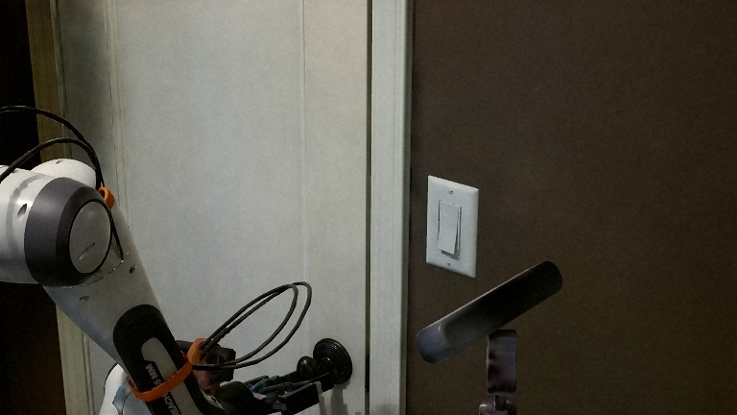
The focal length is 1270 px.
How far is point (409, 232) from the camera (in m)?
1.626
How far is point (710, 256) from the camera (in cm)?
136.7
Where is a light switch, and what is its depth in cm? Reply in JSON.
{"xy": [451, 241], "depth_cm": 157.3}
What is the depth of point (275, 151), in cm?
174.7
